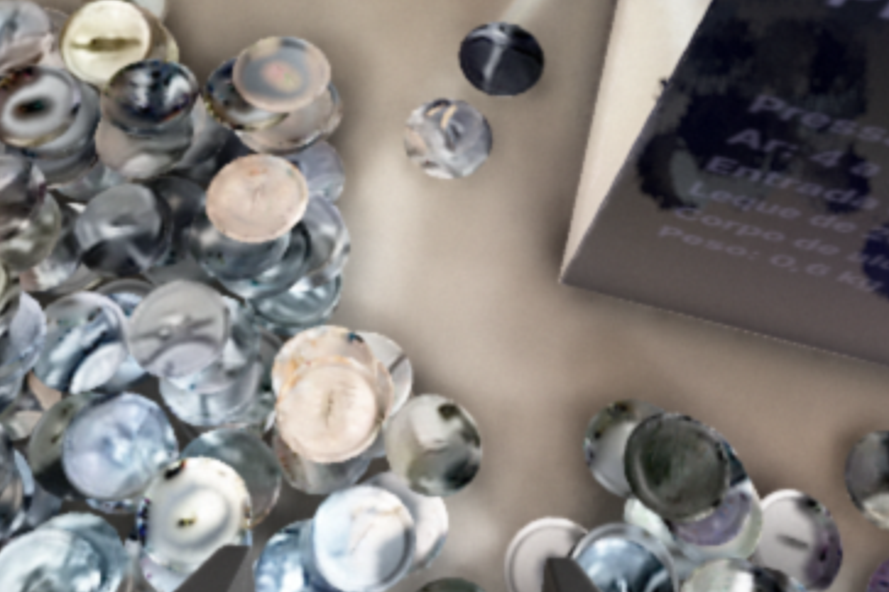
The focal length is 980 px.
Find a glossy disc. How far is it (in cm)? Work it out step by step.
Pixel: (82, 326)
Endpoints: (72, 393), (93, 293)
Apparent size = √((93 - 72)² + (393 - 293)²) = 102 px
Real size ≈ 2.0 cm
Distance from the camera = focal length × real size / apparent size = 980 × 2.0 / 102 = 19.2 cm
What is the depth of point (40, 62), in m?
0.218
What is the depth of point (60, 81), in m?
0.211
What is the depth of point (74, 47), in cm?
21.8
